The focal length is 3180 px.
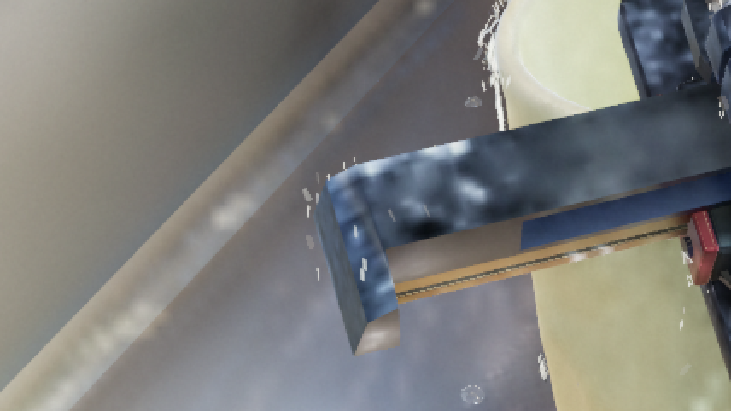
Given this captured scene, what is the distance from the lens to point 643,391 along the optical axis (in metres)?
0.45

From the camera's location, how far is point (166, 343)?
0.58 metres

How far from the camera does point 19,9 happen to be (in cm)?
51.6

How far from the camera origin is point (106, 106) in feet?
1.82

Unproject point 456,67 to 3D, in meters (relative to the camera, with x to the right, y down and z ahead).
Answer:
(0.018, -0.028, 0.640)

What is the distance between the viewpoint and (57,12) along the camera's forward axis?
1.731 feet

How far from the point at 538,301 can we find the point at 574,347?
0.01 metres

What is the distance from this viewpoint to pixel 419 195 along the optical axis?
33.6cm

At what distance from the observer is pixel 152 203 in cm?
58.6

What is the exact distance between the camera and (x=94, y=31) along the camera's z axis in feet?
1.78

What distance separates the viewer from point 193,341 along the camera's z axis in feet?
1.91

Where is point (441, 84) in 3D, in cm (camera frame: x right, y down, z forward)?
(1.5, -2.4, 63.6)

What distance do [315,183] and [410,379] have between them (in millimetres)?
54

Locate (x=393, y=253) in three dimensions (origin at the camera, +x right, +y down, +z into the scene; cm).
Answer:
(0.3, 0.5, 33.4)
